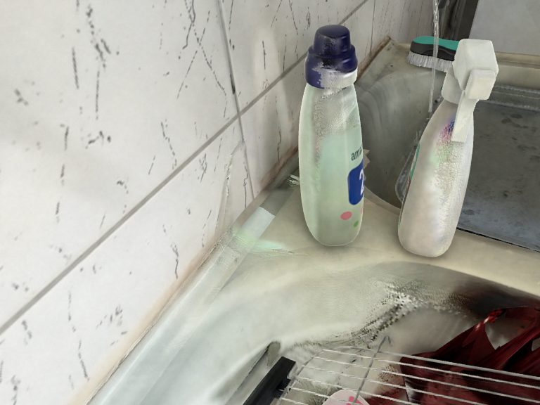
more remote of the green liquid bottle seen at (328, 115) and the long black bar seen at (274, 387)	The long black bar.
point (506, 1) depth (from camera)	130.1 cm.
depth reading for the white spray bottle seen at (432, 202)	37.4 cm.
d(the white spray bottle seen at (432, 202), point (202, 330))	27.1 cm.
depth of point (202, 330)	39.3 cm.
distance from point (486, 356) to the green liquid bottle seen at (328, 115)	31.7 cm.
